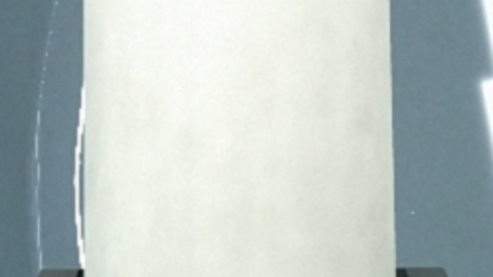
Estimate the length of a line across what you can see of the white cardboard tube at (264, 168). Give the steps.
Real span: about 3.7 cm
Opposite edges: (85, 170), (393, 168)
Span in the image = sqrt((393 - 85)^2 + (170 - 168)^2) = 308 px
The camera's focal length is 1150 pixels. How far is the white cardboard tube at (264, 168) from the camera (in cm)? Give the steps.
Distance = focal length * real span / span in the image = 1150 * 3.7 / 308 = 13.8 cm
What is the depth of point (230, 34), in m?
0.128
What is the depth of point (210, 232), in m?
0.126
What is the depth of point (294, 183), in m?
0.128
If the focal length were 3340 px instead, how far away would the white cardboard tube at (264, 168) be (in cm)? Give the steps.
Distance = focal length * real span / span in the image = 3340 * 3.7 / 308 = 40.1 cm
